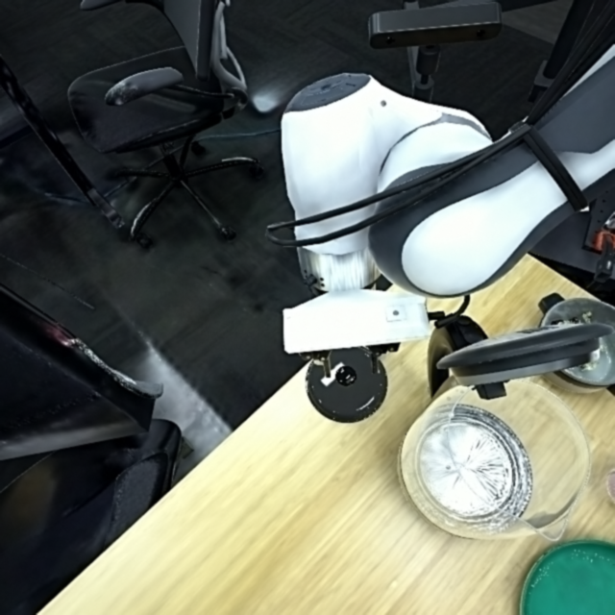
What is the range offset of the office chair at (117, 103) behind the spot at pixel (282, 421)? Measure in millimeters. Format: JSON

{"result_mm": 493}

What is the range offset of the spot at pixel (377, 151) behind the spot at pixel (539, 218)? Measure in millimeters. Format: JSON

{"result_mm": 82}

What is the range offset of the spot at pixel (180, 4) behind the spot at pixel (397, 393)? Measure in millimeters. Format: JSON

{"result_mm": 718}

Q: distance between the glass kettle at (480, 430) and the spot at pixel (539, 218)? Measure in millimeters. Format: JSON

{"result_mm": 361}

In the actual world, the office chair at (117, 103) is how far from the spot at pixel (397, 393)? Measure in millimeters. Format: JSON

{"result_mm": 1041}

What's the depth of the glass kettle at (480, 430) in this frame? Measure in millimeters. Format: JSON

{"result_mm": 528}

The spot at pixel (447, 183) closer than 580 mm to the lens? Format: JSON

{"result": true}

Tell me how far into the scene the spot at pixel (285, 473) sits, measured from the camera. Measure in millimeters. Format: JSON

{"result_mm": 567}

